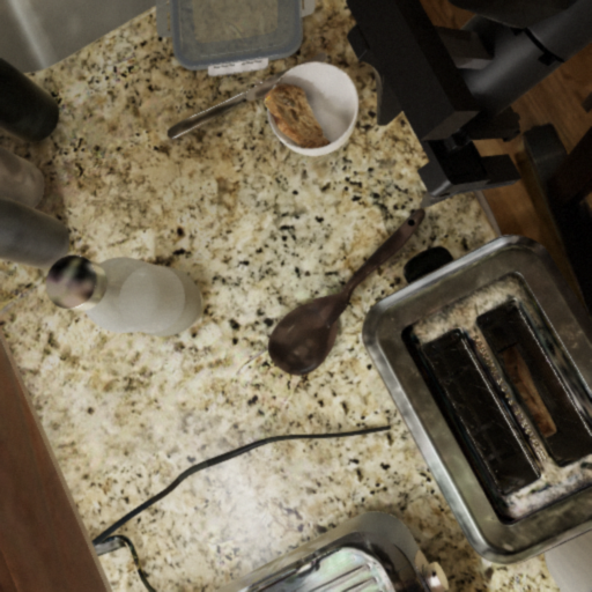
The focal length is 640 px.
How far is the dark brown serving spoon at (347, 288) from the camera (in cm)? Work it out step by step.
Real size ~ 25.0 cm
Endpoints: (278, 367), (417, 209)
Apparent size = sqrt((417 - 278)**2 + (367 - 209)**2) = 210 px
Depth = focal length * real size / apparent size = 640 * 25.0 / 210 = 76.2 cm
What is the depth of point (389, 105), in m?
0.49
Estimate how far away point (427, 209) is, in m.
0.77
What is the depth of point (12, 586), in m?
0.23
